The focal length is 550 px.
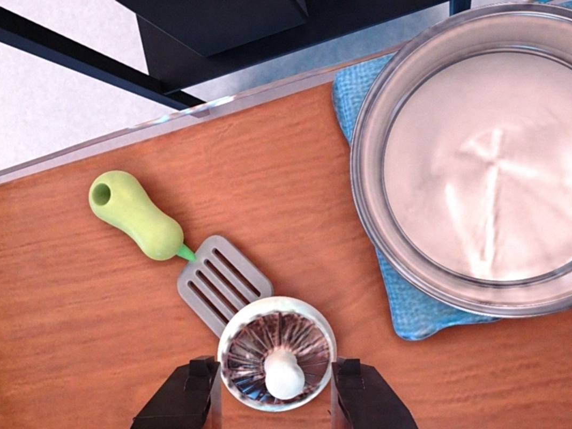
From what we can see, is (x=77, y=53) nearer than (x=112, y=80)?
Yes

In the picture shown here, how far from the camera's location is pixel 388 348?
0.22m

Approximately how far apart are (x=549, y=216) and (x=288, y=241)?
99 mm

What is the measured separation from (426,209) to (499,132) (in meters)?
0.04

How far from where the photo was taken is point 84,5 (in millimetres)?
1095

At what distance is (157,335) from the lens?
24.7 centimetres

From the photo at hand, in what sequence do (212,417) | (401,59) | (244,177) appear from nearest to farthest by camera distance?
(212,417)
(401,59)
(244,177)

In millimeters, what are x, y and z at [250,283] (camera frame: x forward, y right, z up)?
(235, -15, -29)

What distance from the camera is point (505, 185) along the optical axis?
19.6 cm

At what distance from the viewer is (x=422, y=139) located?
0.20m

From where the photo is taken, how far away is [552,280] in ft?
0.62

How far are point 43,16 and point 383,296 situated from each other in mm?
1130

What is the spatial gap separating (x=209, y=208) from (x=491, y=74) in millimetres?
124

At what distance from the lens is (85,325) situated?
25.8 centimetres

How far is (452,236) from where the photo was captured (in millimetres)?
200

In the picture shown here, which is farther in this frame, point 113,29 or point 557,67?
point 113,29

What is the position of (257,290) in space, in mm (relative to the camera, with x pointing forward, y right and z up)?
(234, -12, -32)
